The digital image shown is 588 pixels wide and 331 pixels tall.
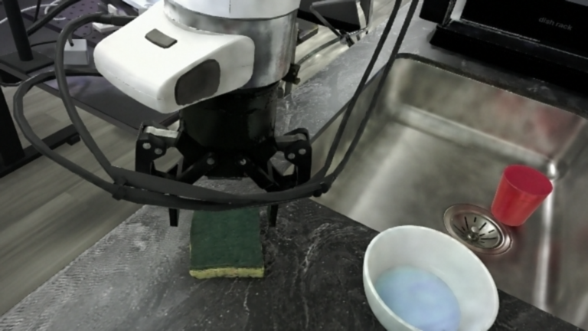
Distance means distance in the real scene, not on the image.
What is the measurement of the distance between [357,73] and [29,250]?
1.268m

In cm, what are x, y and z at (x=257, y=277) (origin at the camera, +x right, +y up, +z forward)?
(-3.5, -10.8, 40.3)

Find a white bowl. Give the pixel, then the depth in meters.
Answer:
(400,273), 0.413 meters

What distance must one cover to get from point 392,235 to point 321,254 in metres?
0.076

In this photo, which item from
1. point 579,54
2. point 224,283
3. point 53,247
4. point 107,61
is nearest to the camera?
point 107,61

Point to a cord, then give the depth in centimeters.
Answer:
[60,4], 76.7 centimeters

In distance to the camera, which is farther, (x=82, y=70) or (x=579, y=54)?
(x=579, y=54)

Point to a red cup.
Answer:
(521, 194)

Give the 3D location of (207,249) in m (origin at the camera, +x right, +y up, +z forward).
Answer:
(-0.082, -0.079, 0.397)

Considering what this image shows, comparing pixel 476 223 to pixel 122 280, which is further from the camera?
pixel 476 223

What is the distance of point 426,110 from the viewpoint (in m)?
0.934

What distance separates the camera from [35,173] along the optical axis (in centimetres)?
168.5

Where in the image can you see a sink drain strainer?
[461,224]

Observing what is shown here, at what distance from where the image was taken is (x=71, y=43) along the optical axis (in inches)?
26.70

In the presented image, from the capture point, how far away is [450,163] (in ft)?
2.781

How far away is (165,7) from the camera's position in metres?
0.262

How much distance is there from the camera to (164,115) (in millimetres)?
673

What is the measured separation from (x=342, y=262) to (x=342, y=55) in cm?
51.3

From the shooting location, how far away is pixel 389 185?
2.524 feet

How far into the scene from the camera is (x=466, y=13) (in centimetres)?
86.1

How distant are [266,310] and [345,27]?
1939 mm
